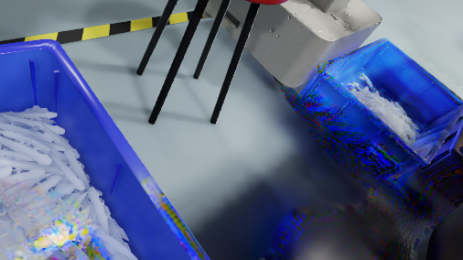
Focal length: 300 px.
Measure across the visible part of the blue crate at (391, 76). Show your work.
Real size ~ 42.0 cm
Opposite edges: (325, 62), (437, 151)
Size in pixels = sqrt((437 - 325)**2 + (151 - 62)**2) = 143 px
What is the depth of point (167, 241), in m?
0.34
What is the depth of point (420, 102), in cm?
129.4
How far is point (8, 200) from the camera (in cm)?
35.2
